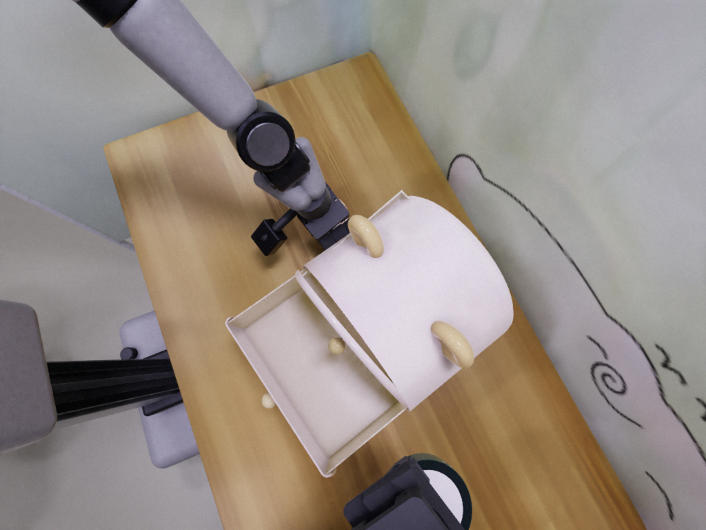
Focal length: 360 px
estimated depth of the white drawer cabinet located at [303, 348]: 50.8 cm
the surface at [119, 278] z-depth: 137.1 cm
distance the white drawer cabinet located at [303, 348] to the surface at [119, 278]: 119.5 cm
